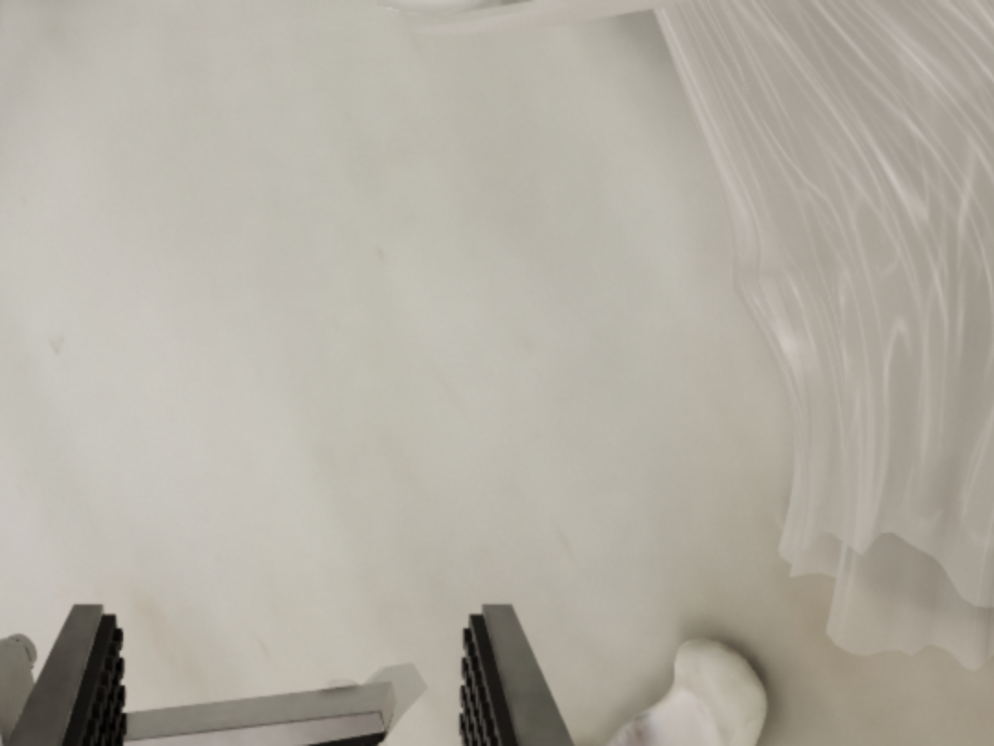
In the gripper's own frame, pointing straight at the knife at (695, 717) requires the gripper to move down.
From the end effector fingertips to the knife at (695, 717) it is 11.7 in.
